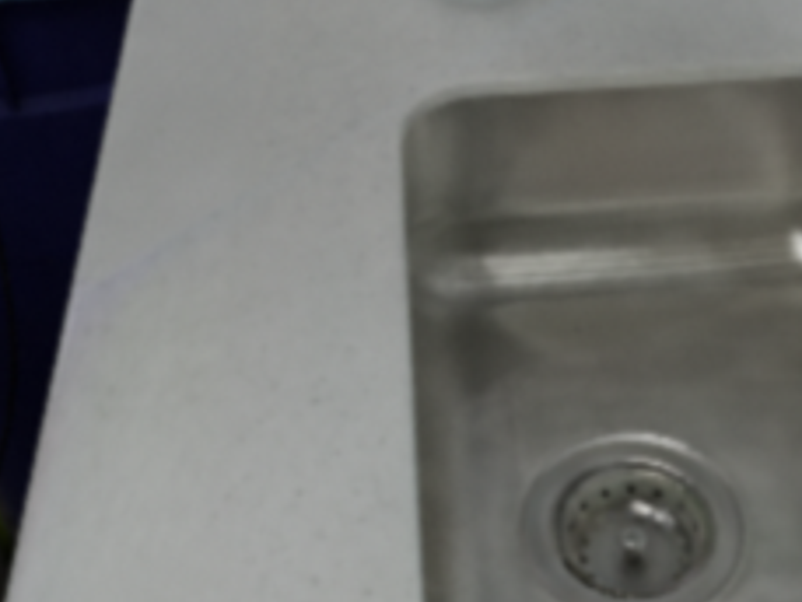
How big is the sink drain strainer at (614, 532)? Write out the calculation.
Real size ≈ 8.2 cm
Edge pixels: (556, 532), (710, 532)
Apparent size = 710 − 556 = 154 px
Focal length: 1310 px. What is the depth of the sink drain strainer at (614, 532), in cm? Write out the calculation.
Distance = focal length × real size ÷ apparent size = 1310 × 8.2 ÷ 154 = 69.8 cm
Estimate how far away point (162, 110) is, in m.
0.691
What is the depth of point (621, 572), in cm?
70.0
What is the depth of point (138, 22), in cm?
75.0
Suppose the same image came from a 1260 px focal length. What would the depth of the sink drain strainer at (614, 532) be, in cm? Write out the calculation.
Distance = focal length × real size ÷ apparent size = 1260 × 8.2 ÷ 154 = 67.1 cm
